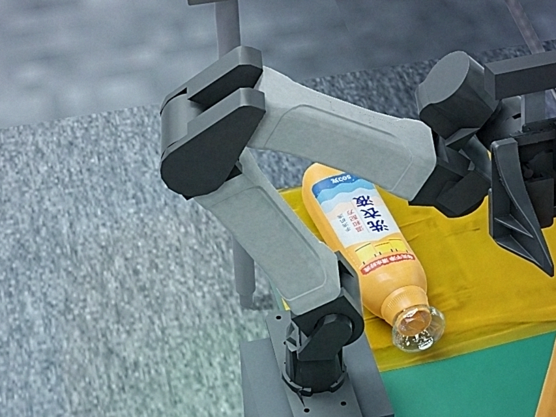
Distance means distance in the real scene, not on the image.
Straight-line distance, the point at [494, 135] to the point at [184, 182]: 0.3 m.
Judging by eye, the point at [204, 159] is 1.5 m from the camera.
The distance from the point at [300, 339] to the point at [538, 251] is 0.4 m.
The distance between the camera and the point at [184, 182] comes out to 1.5 m.
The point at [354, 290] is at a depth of 1.6 m.
